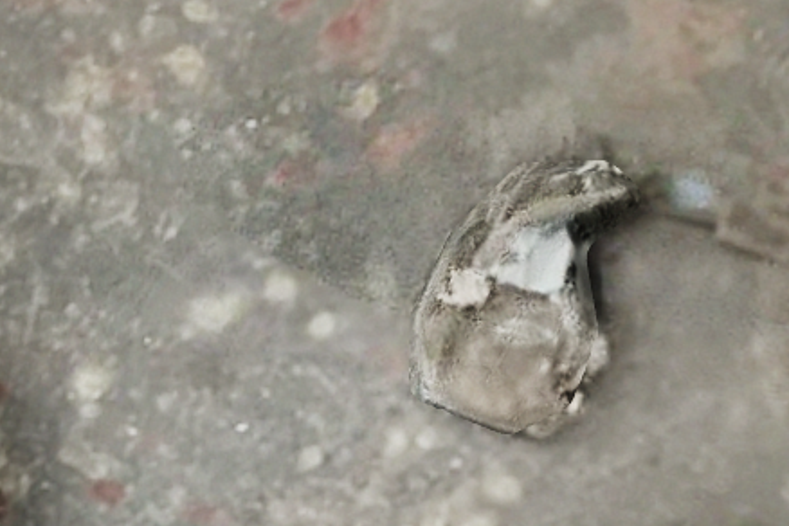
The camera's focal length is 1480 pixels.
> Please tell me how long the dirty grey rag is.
The object referred to as the dirty grey rag is roughly 10.6 cm long.
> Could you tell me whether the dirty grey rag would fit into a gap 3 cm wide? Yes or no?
No.
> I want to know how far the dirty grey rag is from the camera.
The dirty grey rag is at a depth of 55.9 cm.
